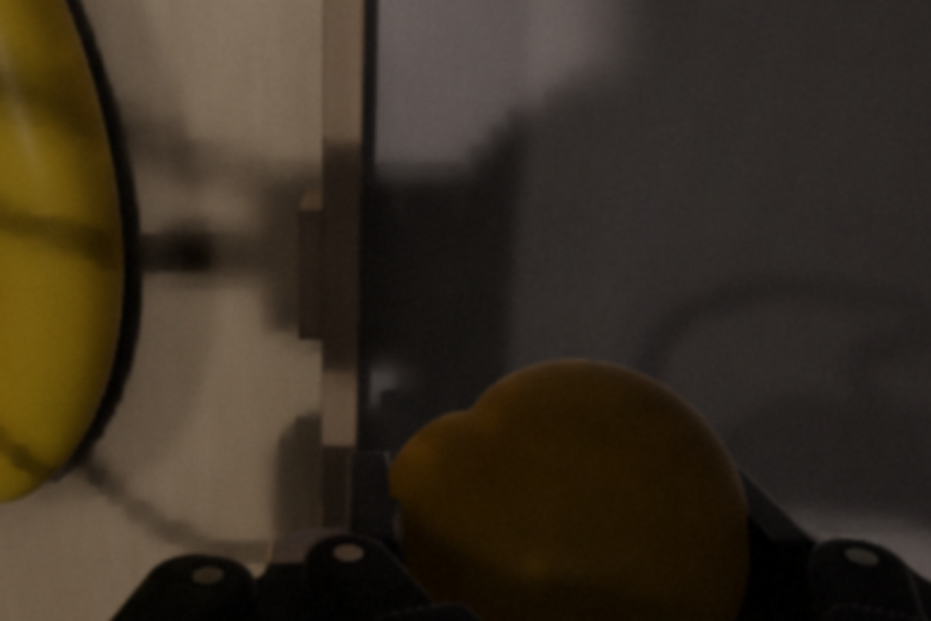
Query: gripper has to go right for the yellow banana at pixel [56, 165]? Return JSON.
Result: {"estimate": false}
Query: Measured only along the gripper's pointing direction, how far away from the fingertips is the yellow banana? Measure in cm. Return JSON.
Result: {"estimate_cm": 6.1}
